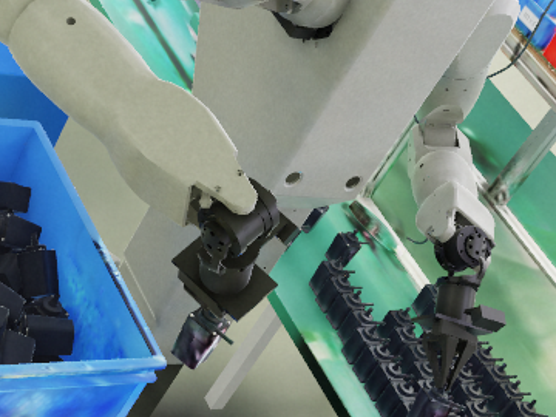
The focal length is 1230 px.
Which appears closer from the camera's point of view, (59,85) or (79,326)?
(59,85)

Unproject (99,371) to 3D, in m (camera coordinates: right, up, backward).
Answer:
(-0.210, -0.192, -1.435)

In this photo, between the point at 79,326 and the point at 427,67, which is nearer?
the point at 79,326

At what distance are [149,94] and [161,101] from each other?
15 millimetres

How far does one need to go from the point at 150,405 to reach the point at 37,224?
2.121ft

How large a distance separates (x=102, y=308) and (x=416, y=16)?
22.61 inches

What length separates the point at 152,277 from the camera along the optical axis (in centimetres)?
204.7

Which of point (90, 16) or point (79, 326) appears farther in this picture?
point (79, 326)

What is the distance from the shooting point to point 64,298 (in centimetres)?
166.2

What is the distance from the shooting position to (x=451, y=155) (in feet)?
7.061

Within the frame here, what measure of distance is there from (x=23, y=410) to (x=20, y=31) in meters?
0.455

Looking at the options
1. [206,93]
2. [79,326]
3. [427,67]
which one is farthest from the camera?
[206,93]

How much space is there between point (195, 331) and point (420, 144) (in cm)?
90.5

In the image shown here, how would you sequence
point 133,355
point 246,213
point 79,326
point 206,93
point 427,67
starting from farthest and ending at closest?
point 206,93 → point 427,67 → point 79,326 → point 133,355 → point 246,213

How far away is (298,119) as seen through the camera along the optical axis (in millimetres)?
1777

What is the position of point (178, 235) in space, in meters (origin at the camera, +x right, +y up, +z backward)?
(-0.161, -0.044, -1.993)

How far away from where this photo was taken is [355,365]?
7.539 ft

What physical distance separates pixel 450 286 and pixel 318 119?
0.333 metres

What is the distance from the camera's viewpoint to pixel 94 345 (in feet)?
5.246

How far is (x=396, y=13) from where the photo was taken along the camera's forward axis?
1671 millimetres

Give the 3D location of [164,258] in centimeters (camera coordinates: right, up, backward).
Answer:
(-18.7, -8.2, -202.1)

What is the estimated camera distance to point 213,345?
1.467 metres

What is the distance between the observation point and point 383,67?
5.709ft
